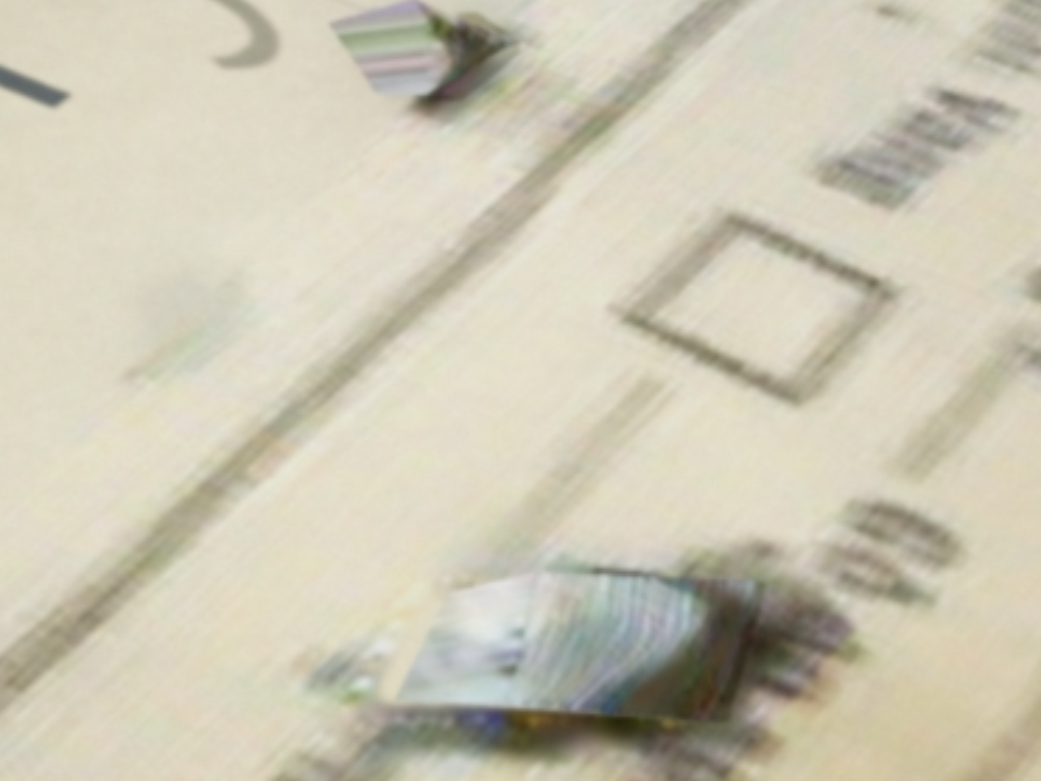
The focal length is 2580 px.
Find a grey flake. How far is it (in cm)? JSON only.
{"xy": [591, 653], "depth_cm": 25.6}
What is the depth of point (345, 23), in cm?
33.6
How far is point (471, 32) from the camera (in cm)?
33.2
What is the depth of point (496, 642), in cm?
25.8
